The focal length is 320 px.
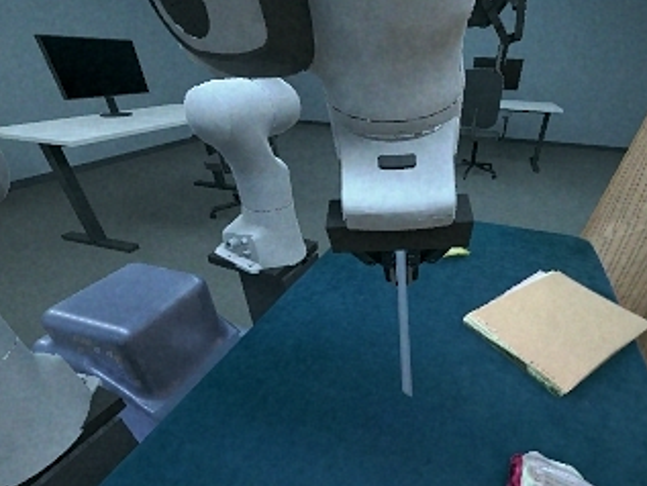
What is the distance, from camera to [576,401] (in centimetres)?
40.6

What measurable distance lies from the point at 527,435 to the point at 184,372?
679mm

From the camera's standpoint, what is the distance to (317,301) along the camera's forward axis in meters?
0.69

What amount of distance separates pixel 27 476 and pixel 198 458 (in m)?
0.18

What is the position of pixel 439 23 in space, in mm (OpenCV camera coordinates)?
(55, -100, 141)

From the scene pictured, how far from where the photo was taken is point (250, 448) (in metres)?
0.45

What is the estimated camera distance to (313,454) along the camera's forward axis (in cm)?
42.1

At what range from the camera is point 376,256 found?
32.7cm

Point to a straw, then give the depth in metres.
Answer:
(403, 323), 0.348 metres

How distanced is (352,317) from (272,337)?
0.498ft

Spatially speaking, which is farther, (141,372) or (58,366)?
(141,372)

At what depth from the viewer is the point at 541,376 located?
0.43 m

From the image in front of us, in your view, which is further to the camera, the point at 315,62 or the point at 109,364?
the point at 109,364

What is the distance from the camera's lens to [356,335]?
59.3 centimetres

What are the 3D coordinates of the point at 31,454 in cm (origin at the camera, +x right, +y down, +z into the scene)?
(-32.4, 24.8, 45.0)

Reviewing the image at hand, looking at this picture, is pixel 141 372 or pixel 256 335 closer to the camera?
pixel 256 335

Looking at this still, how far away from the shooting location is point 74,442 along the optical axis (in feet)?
1.61

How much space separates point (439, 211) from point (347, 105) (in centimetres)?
7.9
